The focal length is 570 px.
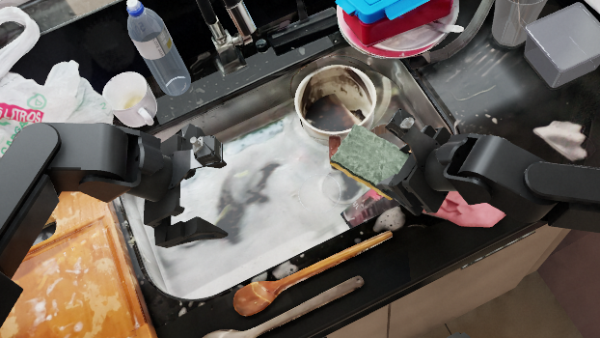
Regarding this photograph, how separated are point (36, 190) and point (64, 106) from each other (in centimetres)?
38.1

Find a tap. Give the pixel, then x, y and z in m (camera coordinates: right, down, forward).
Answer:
[226, 43], at (-0.133, -0.226, 1.037)

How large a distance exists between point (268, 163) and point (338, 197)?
154 millimetres

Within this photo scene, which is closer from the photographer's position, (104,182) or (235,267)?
(104,182)

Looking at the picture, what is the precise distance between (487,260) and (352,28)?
514 mm

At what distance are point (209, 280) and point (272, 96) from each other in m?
0.378

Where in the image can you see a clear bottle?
(164, 53)

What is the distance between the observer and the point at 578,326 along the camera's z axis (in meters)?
1.533

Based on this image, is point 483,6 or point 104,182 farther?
point 483,6

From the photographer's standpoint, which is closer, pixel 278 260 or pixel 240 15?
pixel 240 15

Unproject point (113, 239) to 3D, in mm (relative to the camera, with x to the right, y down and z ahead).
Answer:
(-303, 115, 932)

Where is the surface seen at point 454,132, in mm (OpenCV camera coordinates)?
(271, -63, 1001)

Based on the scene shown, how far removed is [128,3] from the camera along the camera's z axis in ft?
2.934

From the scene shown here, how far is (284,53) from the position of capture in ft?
3.606

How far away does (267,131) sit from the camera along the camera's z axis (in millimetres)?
1144

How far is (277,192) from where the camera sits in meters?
1.082

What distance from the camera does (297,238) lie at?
1036mm

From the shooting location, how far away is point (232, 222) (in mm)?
1066

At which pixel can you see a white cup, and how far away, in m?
(136,94), 1.081 m

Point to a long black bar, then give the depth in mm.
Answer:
(323, 26), 1096 mm

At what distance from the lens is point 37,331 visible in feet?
2.880

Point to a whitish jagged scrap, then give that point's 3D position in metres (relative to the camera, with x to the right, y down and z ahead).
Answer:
[571,144], at (0.447, -0.040, 0.942)
